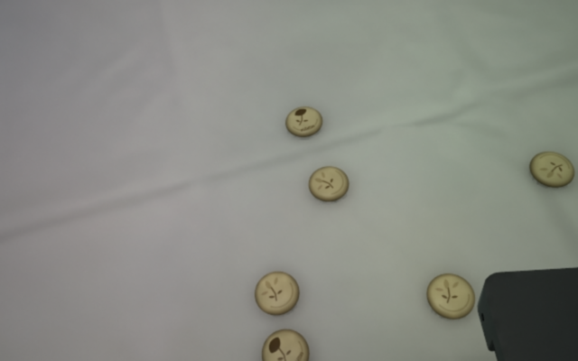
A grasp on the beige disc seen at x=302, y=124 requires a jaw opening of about 25 mm.
